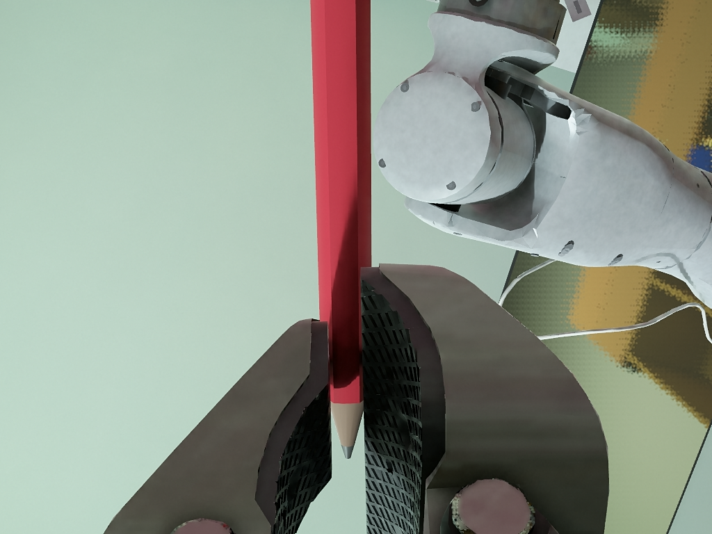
the spot at pixel x=294, y=382 further than 0.06 m from cam
Answer: Yep
How far does the spot at pixel x=322, y=217 sit from the spot at pixel x=691, y=350?
Answer: 2.00 m
What's the camera depth reading for the spot at pixel x=165, y=240?
Answer: 1.89 m
How far does the spot at pixel x=31, y=194 lie from the point of view of this shot?
Answer: 1.86 m
